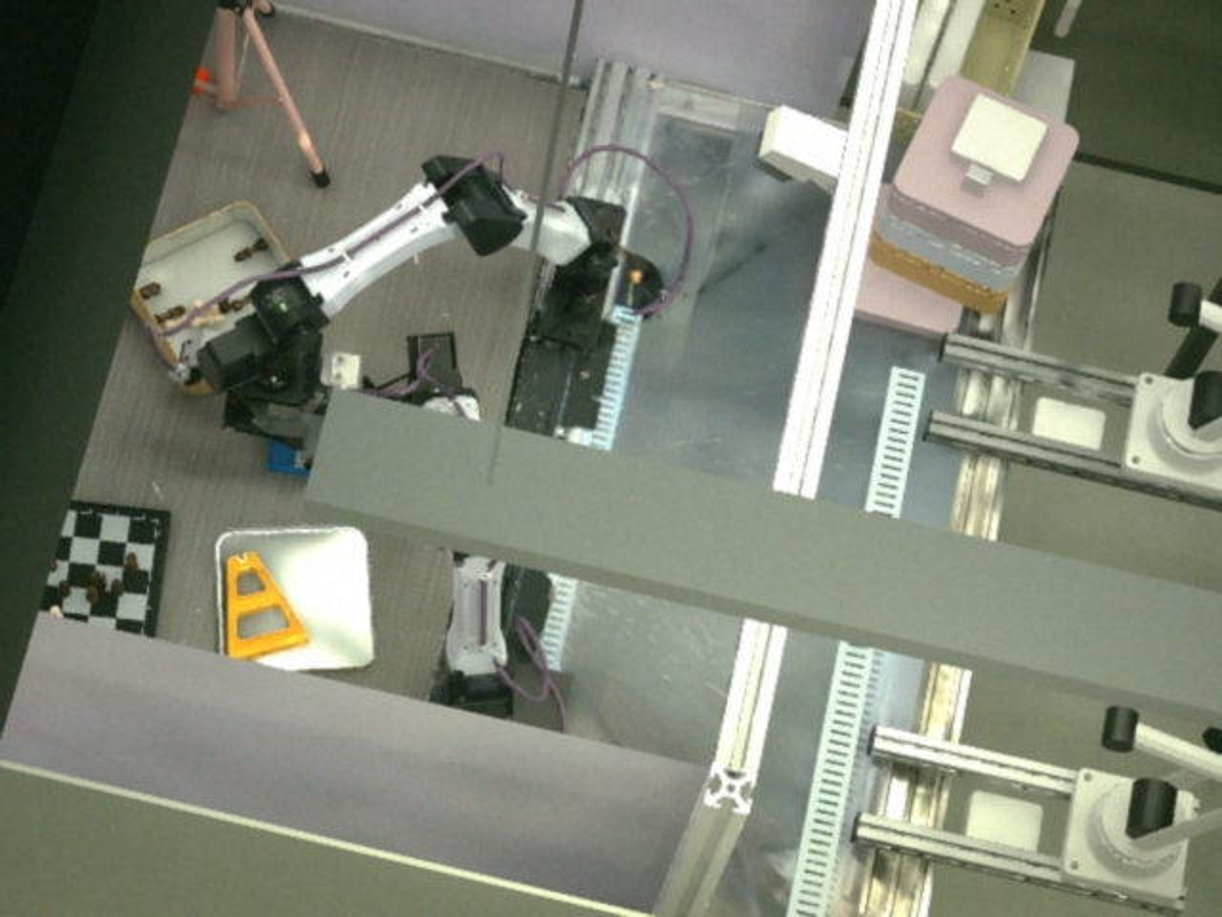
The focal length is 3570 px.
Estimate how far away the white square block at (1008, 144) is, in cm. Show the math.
True span ≈ 9.5 cm
Edge pixels: (962, 123), (1034, 156)
Span in pixels = √((1034 − 962)² + (156 − 123)²) = 79 px
Distance = focal length × true span ÷ span in pixels = 3570 × 9.5 ÷ 79 = 429.3 cm
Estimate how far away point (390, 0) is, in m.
4.520
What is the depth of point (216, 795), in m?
3.549
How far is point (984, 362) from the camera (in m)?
4.385
